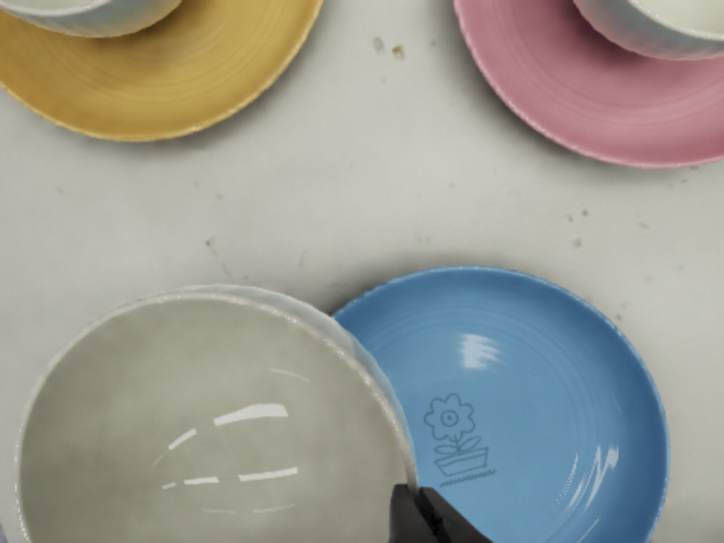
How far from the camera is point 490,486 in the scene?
255 mm

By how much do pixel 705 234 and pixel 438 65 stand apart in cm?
16.4

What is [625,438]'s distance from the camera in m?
0.241

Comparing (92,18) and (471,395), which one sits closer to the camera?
(92,18)

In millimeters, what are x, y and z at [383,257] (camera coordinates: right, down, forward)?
(12, -8, 249)

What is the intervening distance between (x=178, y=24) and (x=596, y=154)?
220 mm

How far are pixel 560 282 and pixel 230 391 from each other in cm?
17.7

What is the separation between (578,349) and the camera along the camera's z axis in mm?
240

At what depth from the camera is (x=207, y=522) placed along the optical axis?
0.174 m

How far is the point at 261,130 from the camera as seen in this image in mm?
245

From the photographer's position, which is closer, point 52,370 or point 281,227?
point 52,370

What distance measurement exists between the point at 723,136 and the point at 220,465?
0.272 m

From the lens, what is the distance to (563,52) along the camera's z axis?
0.759 ft

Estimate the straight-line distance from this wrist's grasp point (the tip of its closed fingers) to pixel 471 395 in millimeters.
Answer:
138

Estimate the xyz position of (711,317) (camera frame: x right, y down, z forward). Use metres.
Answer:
(0.184, 0.024, 0.244)

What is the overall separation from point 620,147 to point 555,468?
0.565 feet

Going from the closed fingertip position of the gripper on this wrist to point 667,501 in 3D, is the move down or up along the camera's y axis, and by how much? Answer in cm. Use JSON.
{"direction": "down", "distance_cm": 7.2}

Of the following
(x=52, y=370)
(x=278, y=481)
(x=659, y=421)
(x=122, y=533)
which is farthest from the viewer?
(x=659, y=421)

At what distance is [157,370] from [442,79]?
0.194 metres

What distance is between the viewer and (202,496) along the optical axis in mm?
177

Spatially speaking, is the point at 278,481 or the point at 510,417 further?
the point at 510,417

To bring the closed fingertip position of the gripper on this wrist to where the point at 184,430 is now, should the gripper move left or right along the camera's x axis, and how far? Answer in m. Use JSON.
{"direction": "left", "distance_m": 0.083}

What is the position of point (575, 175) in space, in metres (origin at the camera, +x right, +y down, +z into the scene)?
(0.111, -0.050, 0.240)

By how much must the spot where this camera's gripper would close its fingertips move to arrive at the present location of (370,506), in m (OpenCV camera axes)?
(-0.010, 0.026, 0.038)

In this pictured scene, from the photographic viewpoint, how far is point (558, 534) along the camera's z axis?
252mm

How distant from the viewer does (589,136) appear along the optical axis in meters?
0.228

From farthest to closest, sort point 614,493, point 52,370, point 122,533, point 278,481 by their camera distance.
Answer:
point 614,493
point 278,481
point 122,533
point 52,370
